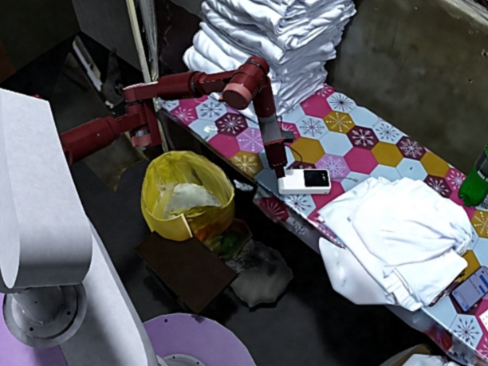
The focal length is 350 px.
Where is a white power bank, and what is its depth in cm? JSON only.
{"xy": [306, 183], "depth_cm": 94.8}
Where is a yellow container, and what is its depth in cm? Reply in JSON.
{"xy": [182, 205], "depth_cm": 123.7}
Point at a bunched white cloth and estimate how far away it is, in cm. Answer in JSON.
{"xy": [383, 225], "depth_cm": 85.4}
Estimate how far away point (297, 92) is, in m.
1.110
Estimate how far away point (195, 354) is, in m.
1.115
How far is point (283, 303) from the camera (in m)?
1.545
